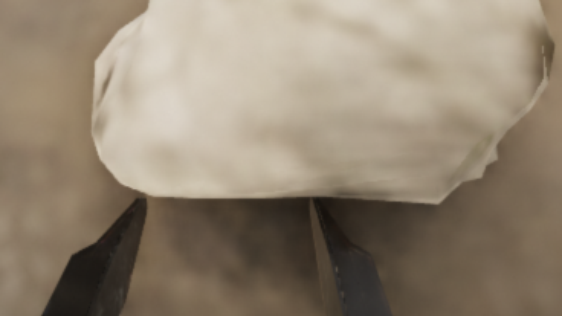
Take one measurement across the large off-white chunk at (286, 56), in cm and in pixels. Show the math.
Actual size ~ 15.2 cm
Endpoints: (102, 52), (551, 64)
Size in the image = sqrt((551 - 102)**2 + (64 - 52)**2) = 449 px
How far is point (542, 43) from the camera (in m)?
0.113
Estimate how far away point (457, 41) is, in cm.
11.0
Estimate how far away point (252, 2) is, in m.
0.116
